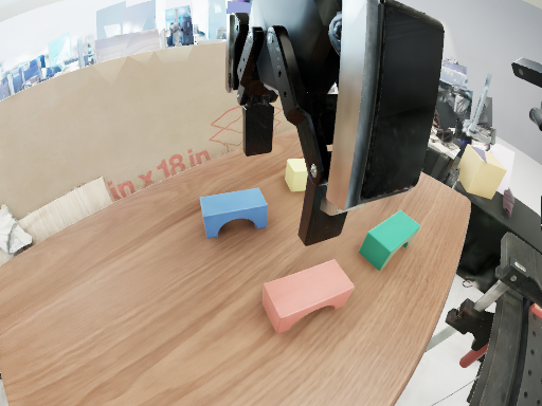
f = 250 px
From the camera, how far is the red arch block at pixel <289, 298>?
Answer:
Close to 158 mm.
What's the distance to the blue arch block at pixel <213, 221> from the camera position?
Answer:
Maybe 221 mm.
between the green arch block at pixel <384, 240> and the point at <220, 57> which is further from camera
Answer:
I'd go with the point at <220, 57>.
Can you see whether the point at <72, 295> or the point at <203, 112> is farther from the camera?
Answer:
Probably the point at <203, 112>.
